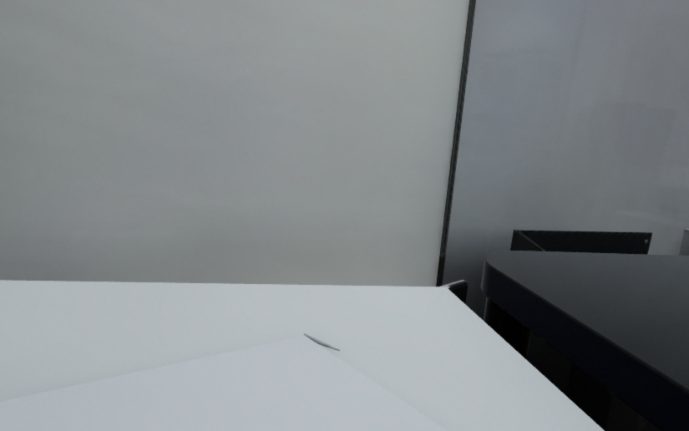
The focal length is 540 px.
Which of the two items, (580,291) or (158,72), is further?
(158,72)

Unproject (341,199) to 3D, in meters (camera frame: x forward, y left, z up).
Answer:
(1.151, 0.004, 0.034)

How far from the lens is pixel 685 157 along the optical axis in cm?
151.8

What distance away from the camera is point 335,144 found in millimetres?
1122

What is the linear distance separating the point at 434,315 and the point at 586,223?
48.20 inches

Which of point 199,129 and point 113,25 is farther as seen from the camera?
point 199,129

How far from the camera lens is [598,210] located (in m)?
1.432

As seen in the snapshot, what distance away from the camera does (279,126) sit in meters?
1.073

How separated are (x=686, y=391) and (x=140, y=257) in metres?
0.963

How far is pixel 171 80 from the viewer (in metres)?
0.987

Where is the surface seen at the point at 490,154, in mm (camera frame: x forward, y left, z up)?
(1266, -348, 146)

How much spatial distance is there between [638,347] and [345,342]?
0.155 meters

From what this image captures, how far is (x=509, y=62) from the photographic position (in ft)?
4.050

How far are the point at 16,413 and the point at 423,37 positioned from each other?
1.079 meters

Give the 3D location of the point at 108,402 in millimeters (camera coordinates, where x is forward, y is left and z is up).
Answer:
(224, 97, -77)

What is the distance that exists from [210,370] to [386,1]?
995mm

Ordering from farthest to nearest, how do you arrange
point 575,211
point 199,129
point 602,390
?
point 575,211 > point 602,390 > point 199,129

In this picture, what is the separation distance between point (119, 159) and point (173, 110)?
0.419 feet

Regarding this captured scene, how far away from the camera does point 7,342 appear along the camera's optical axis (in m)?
0.278

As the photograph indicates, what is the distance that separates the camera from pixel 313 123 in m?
1.096

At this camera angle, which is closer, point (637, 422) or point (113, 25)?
point (113, 25)

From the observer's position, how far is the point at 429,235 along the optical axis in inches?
49.25

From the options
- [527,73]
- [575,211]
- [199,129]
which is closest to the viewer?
[199,129]
